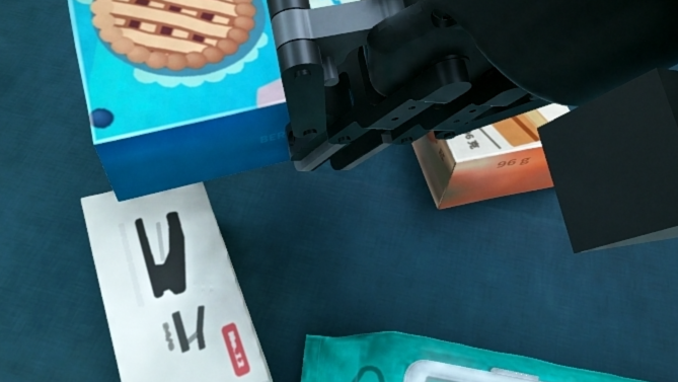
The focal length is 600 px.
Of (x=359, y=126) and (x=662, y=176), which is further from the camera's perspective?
(x=359, y=126)

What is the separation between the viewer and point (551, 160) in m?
0.11

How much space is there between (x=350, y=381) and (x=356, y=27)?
18.6 cm

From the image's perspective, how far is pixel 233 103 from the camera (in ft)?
0.82

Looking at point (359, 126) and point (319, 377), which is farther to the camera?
point (319, 377)

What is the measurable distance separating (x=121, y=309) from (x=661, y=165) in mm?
254

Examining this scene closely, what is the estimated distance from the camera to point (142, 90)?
0.813 ft

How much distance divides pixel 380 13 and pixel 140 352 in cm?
19.5

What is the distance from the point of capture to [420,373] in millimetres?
283

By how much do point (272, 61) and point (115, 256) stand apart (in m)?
0.13

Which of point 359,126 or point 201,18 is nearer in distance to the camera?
point 359,126

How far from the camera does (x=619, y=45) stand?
0.431 feet

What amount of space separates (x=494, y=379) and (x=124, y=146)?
197 mm

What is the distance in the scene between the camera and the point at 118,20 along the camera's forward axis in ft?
0.86

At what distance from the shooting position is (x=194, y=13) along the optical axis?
26.9cm

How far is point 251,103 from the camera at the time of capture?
9.82 inches

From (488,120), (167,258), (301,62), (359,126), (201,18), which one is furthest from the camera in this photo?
(167,258)

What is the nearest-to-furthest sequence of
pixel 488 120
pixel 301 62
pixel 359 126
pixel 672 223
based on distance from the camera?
pixel 672 223, pixel 301 62, pixel 359 126, pixel 488 120

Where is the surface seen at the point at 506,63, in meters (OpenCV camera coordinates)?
(0.041, -0.031, 0.146)

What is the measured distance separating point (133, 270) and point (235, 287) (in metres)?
0.05

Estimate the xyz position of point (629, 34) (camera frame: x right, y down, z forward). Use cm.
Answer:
(6.3, -3.4, 12.8)

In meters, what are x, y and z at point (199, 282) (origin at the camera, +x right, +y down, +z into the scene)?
(-0.069, 0.045, 0.296)

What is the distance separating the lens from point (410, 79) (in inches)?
7.34
